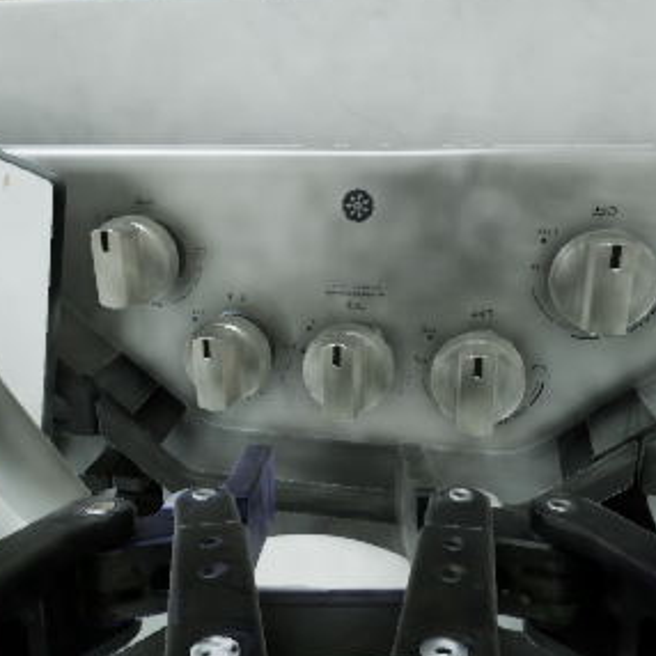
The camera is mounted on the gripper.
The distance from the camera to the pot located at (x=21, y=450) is 18.7 centimeters.
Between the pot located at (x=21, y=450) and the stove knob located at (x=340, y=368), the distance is 13.7 centimeters.
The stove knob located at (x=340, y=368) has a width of 4.4 centimeters.
